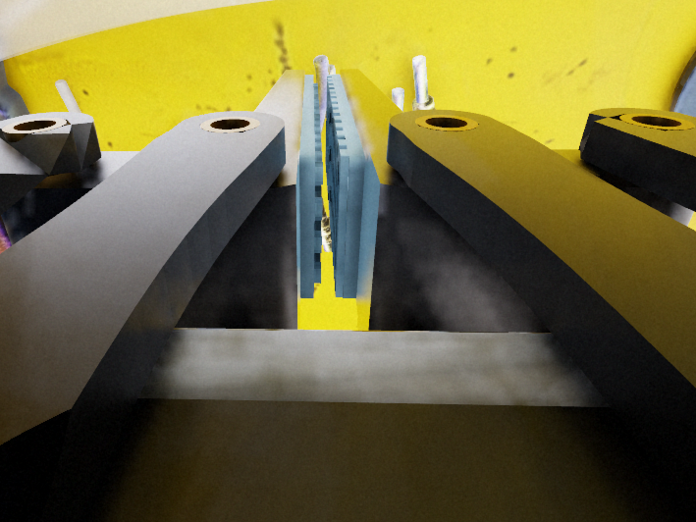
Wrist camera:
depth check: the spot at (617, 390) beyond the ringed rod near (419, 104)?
No

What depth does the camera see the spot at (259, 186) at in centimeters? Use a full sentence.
The picture puts the spot at (259, 186) at a depth of 3.8cm.

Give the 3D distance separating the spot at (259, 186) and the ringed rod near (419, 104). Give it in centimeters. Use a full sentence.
A straight line from the spot at (259, 186) to the ringed rod near (419, 104) would be 11.6cm long.

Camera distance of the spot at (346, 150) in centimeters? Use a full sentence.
Along the camera's viewing axis, the spot at (346, 150) is 5.8cm out.

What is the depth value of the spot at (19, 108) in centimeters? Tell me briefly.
The scene depth at the spot at (19, 108) is 13.2cm.

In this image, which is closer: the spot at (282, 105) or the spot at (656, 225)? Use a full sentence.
The nearer to the camera, of the spot at (282, 105) and the spot at (656, 225), is the spot at (656, 225).

